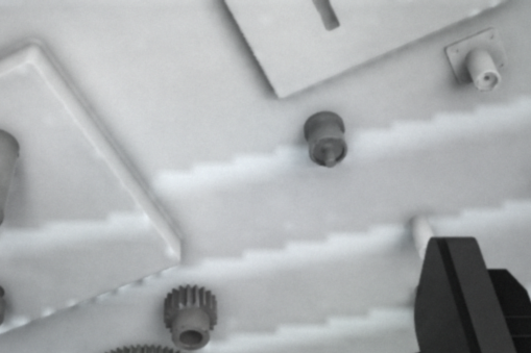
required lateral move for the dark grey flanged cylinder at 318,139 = right
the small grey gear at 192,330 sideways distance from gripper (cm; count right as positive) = 0.2
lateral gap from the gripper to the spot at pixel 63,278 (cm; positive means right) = -4.9
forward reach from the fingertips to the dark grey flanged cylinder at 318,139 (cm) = 14.3
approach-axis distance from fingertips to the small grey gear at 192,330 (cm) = 14.7
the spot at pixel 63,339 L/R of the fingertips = left
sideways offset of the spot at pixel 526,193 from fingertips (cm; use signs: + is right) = 13.3
